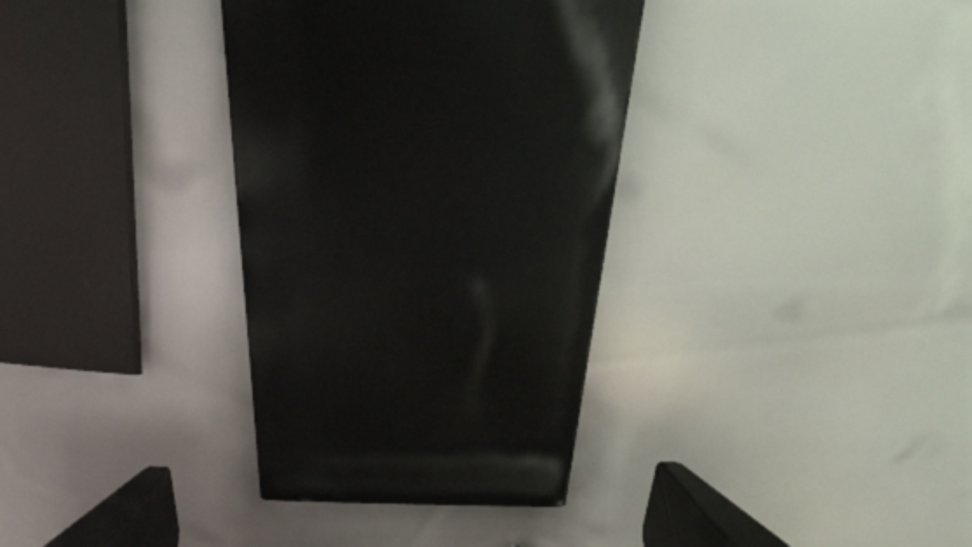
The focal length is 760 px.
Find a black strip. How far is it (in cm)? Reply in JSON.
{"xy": [504, 39], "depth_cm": 8.7}
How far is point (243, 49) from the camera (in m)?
0.088
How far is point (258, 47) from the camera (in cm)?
8.8
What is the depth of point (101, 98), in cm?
9.1
